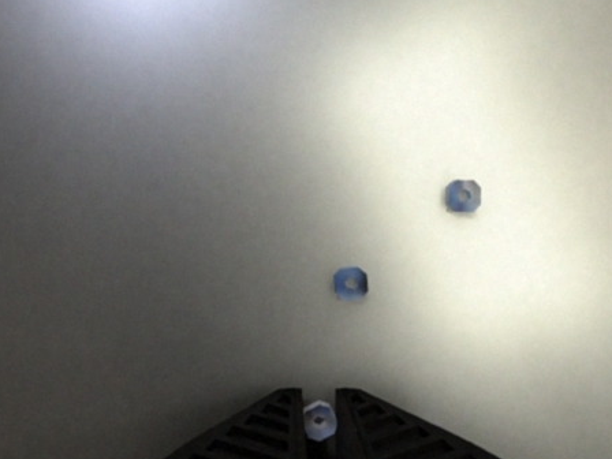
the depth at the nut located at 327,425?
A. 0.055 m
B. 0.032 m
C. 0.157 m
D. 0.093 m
D
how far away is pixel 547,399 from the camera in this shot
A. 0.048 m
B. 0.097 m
B
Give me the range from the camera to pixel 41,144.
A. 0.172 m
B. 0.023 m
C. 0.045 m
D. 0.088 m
D
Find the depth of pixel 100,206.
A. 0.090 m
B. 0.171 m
A
